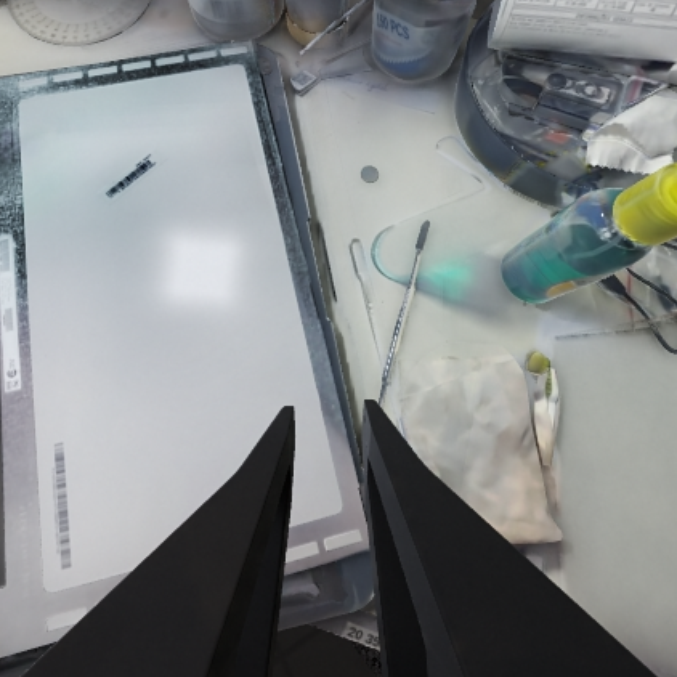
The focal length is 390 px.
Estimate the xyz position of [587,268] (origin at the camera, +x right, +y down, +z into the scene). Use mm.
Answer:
(131, -40, 211)

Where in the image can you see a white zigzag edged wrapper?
(631, 133)

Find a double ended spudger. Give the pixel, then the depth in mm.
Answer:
[417, 246], 278 mm

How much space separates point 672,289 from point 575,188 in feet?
0.350

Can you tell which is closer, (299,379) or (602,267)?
(602,267)

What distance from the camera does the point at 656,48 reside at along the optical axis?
0.681ft

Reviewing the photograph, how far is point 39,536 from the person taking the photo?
0.228 metres

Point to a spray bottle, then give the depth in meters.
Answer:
(587,222), 0.196 meters

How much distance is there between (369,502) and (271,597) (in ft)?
0.091

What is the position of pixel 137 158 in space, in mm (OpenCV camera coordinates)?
(-142, -128, 251)

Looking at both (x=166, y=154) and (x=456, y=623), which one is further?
(x=166, y=154)

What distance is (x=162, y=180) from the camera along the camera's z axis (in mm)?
251

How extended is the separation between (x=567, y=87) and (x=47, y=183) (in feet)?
1.127

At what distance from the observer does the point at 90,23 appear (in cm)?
28.1

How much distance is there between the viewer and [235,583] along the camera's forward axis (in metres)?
0.055

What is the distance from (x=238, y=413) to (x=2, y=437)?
5.29 inches

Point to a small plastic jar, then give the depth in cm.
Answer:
(409,36), 25.4 cm

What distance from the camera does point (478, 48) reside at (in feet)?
0.837

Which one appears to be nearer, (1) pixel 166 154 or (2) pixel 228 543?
(2) pixel 228 543

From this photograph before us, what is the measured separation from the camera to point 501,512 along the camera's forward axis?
0.253 m

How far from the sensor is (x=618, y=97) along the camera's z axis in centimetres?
23.2
